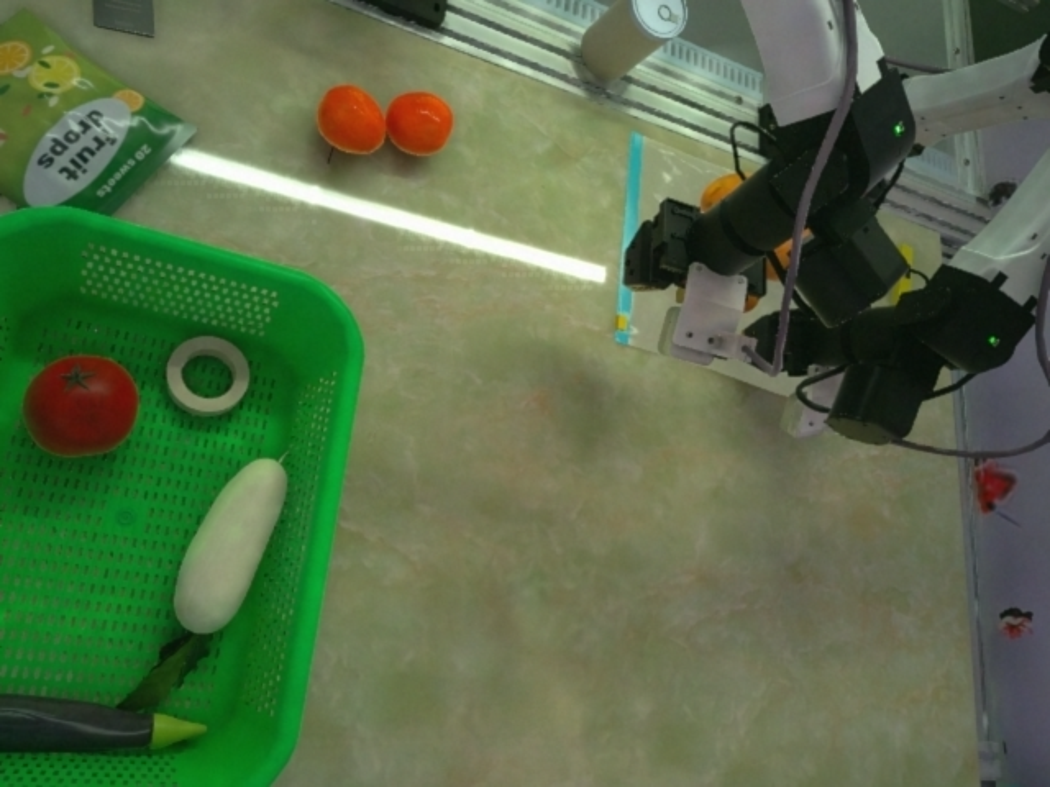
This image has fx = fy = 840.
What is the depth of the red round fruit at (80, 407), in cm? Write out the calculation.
Physical size ≈ 6.8 cm
Edge pixels: (80, 356), (80, 455)
Size in pixels = 455 − 356 = 99 px
Distance from the camera = focal length × physical size ÷ size in pixels = 840 × 6.8 ÷ 99 = 57.7 cm
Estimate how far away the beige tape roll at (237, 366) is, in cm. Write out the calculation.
Physical size ≈ 6.0 cm
Edge pixels: (166, 376), (248, 376)
Size in pixels = 248 − 166 = 82 px
Distance from the camera = focal length × physical size ÷ size in pixels = 840 × 6.0 ÷ 82 = 61.5 cm
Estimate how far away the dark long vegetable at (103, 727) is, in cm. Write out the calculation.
Physical size ≈ 3.1 cm
Edge pixels: (103, 703), (103, 752)
Size in pixels = 752 − 703 = 49 px
Distance from the camera = focal length × physical size ÷ size in pixels = 840 × 3.1 ÷ 49 = 53.1 cm
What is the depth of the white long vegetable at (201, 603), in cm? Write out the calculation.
Physical size ≈ 18.6 cm
Edge pixels: (156, 703), (268, 459)
Size in pixels = √((268 − 156)² + (703 − 459)²) = 268 px
Distance from the camera = focal length × physical size ÷ size in pixels = 840 × 18.6 ÷ 268 = 58.3 cm
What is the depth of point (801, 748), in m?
0.841
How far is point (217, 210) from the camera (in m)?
0.703
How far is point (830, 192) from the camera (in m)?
0.547
